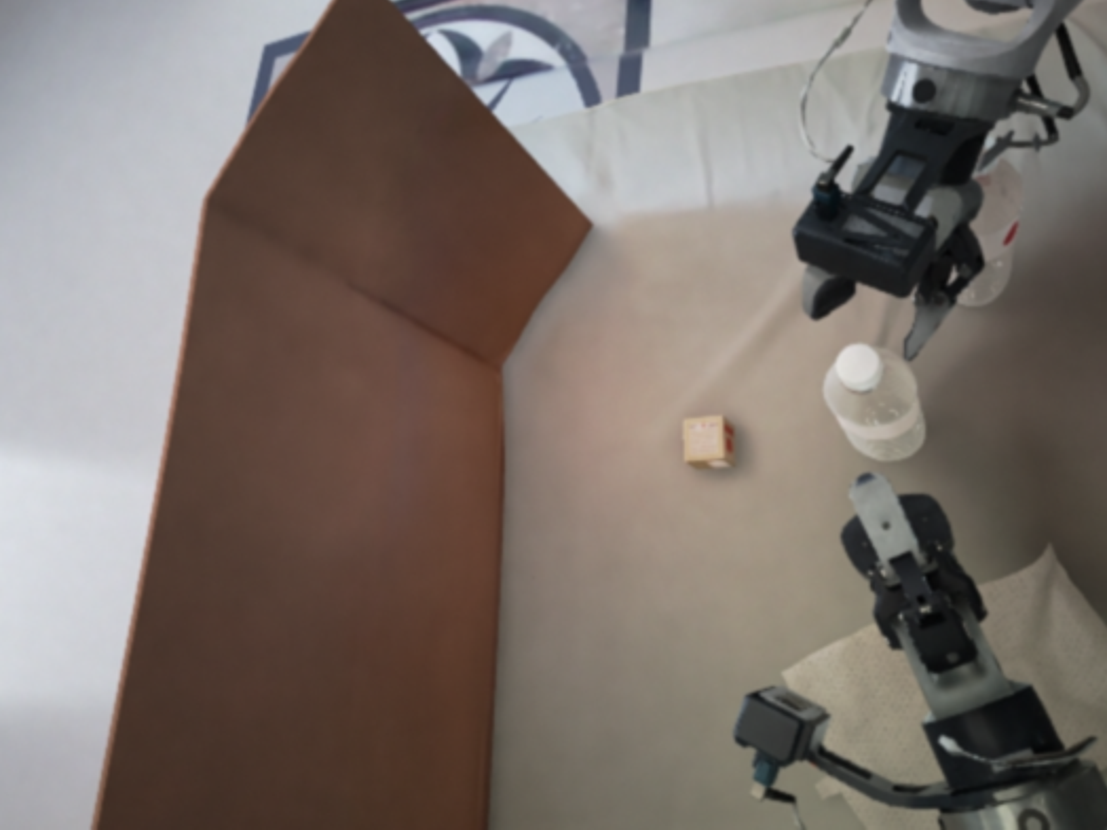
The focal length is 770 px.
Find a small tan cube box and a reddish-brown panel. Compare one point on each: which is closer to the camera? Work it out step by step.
Small tan cube box: pixel (700, 444), depth ≈ 77.7 cm
Reddish-brown panel: pixel (301, 596), depth ≈ 61.0 cm
Comparison: 61.0 < 77.7
Answer: reddish-brown panel
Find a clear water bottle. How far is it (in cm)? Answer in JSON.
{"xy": [890, 421], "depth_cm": 59.2}
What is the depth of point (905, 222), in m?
0.391
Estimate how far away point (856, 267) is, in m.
0.400
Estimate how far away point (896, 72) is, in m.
0.432
